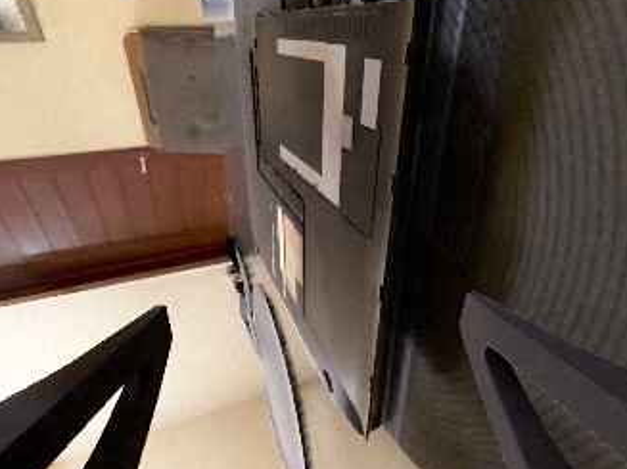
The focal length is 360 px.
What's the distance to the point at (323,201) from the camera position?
Roughly 0.202 m from the viewpoint.
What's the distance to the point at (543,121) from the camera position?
Roughly 0.107 m from the viewpoint.
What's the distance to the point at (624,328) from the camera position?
Roughly 0.103 m from the viewpoint.
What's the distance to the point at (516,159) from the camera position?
Roughly 0.119 m from the viewpoint.
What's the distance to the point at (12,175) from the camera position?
Roughly 1.347 m from the viewpoint.
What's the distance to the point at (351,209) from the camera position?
Roughly 0.173 m from the viewpoint.
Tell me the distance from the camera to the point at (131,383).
About 0.099 m from the camera.
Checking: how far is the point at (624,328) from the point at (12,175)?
~1.791 m
